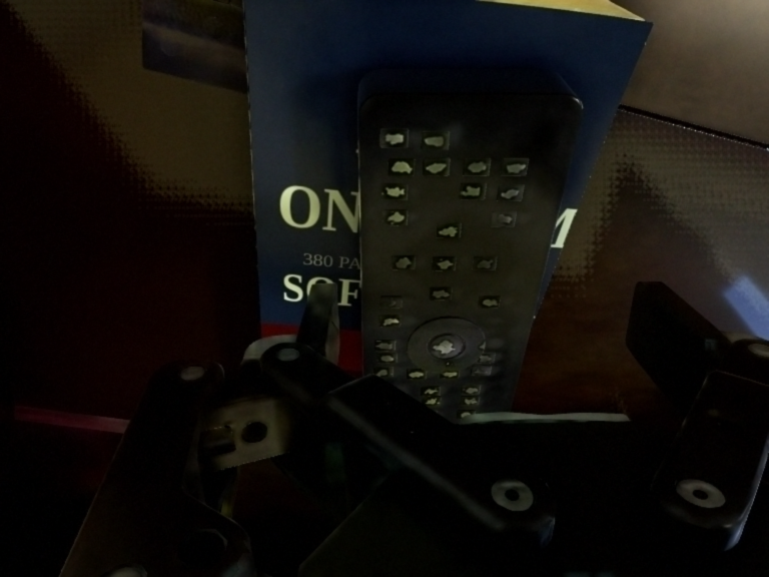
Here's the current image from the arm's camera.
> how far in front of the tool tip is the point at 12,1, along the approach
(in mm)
~33 mm
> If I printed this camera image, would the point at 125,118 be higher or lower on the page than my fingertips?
higher
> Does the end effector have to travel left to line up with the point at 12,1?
yep
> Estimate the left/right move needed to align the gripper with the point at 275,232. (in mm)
left by 66 mm
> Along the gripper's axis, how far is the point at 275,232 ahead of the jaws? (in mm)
~22 mm
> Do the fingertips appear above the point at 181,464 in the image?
yep
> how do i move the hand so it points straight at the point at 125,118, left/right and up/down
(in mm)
left by 119 mm; up by 48 mm
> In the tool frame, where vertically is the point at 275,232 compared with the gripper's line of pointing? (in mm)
up by 14 mm
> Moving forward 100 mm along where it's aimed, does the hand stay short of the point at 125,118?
nope
